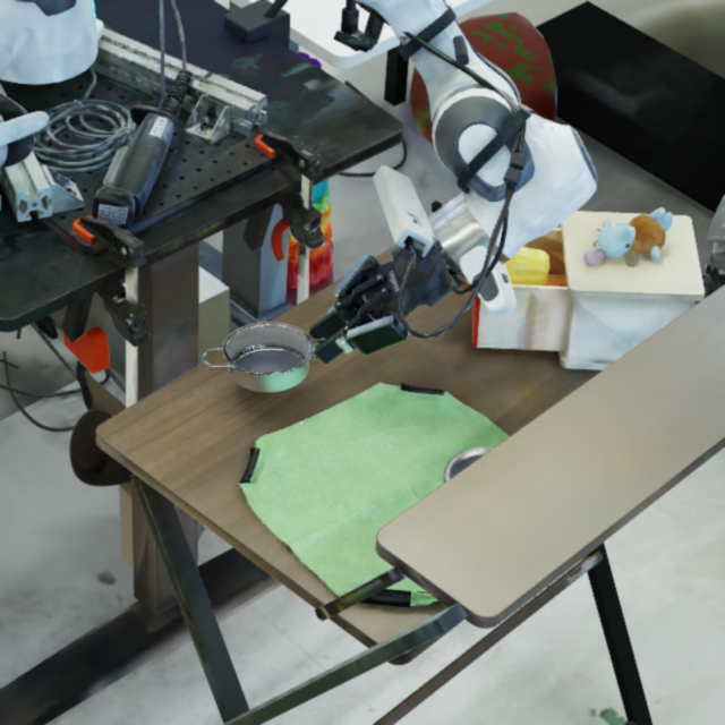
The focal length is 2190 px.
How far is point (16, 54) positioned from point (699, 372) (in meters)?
0.898

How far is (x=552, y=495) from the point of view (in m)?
2.111

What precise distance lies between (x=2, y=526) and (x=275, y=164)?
0.873 metres

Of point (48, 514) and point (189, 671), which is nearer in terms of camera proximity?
point (189, 671)

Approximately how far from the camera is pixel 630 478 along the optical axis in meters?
2.136

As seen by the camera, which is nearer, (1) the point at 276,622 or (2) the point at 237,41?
(2) the point at 237,41

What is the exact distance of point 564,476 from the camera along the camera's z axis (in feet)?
6.995

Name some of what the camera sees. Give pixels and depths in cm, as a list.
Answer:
- silver pot (261,355): 240.1 cm
- plush toy (627,238): 240.5 cm

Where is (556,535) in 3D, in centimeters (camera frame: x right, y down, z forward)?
(18.4, 16.3, 207.0)

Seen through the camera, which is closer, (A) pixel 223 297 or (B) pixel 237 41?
(B) pixel 237 41

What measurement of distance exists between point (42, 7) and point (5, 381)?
3.331 ft

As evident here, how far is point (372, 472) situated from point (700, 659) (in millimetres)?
947

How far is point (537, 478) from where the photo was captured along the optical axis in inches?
83.74

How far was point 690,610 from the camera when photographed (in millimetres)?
3141

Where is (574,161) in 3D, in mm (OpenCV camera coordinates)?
(219, -208, 2258)

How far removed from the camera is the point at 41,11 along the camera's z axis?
254.6 cm

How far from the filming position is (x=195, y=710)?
2951mm

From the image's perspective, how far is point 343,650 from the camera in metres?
3.046
